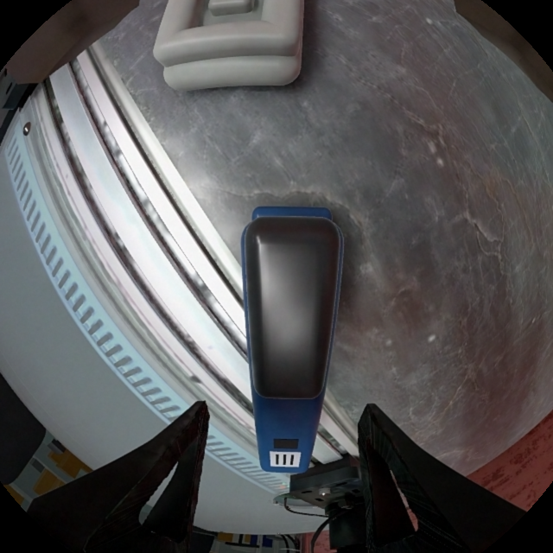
- does the surface at (374, 192) exceed 4.4 cm in distance from the camera
Write 1 for yes and 0 for no.
- 1
- Work out how far the surface at (374, 192) is from the surface at (380, 327).
- 7.1 cm.
- What depth would a depth sensor at the camera report for the surface at (188, 206)?
- 10.8 cm.
- Now find how far the surface at (397, 113) is from the surface at (188, 206).
- 11.2 cm.
- Checking: how far is the surface at (397, 113) from my camera right now?
- 8.2 cm.
